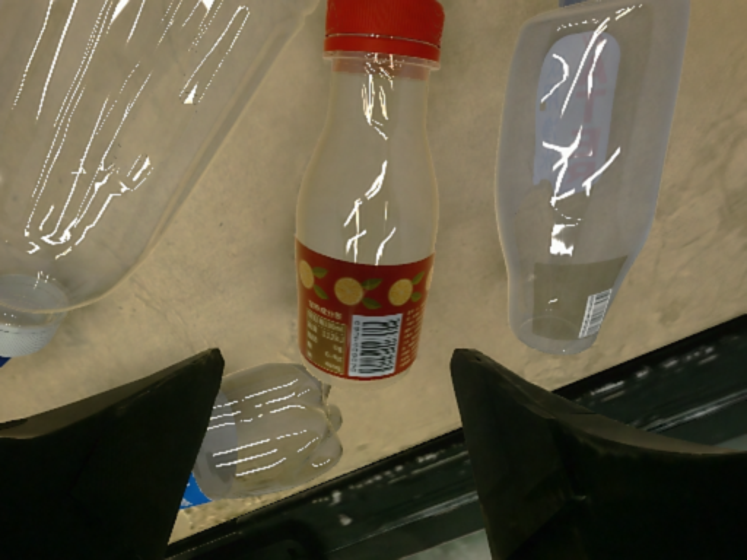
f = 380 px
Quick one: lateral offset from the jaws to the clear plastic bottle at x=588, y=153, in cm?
8.6 cm to the right.

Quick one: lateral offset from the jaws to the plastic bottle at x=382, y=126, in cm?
1.5 cm to the right.

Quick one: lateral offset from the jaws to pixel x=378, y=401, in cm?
1.5 cm to the right.

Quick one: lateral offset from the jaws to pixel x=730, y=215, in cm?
21.4 cm to the right.

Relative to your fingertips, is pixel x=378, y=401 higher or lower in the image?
Lower.

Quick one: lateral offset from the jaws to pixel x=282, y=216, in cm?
3.3 cm to the left.

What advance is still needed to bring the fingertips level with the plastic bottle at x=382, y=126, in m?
About 0.042 m.

